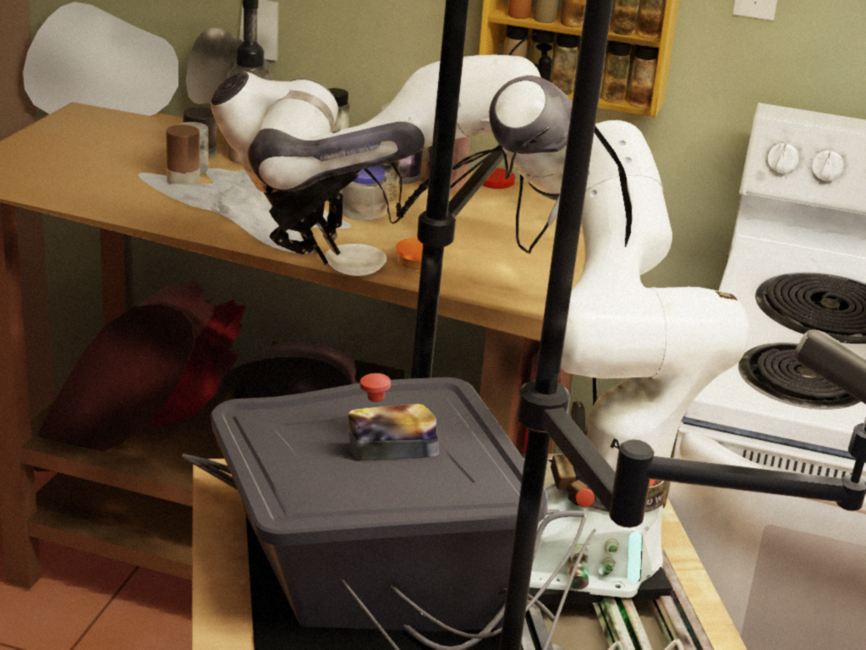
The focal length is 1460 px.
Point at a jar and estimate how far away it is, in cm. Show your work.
Pixel: (177, 149)
Edge pixels: (166, 154), (199, 154)
Size in pixels = 199 - 166 = 33 px
True size ≈ 5.8 cm
Distance = focal length × true size / size in pixels = 1460 × 5.8 / 33 = 256.6 cm
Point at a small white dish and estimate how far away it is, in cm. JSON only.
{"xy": [356, 261], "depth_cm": 242.1}
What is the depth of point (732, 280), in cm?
245.0
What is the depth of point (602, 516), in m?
1.86
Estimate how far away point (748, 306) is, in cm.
237.8
